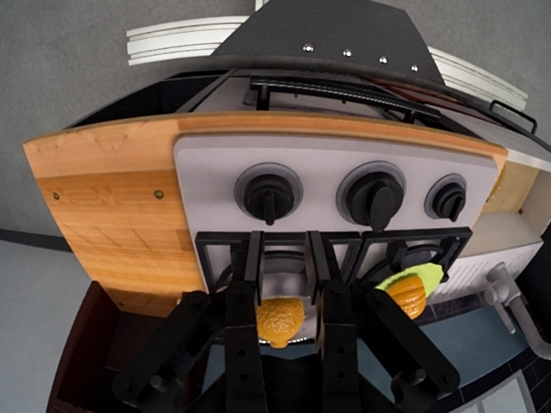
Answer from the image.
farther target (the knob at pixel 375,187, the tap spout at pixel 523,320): The tap spout.
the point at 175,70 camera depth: 61 centimetres.
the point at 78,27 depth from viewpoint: 46 centimetres.
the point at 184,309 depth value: 9 centimetres.
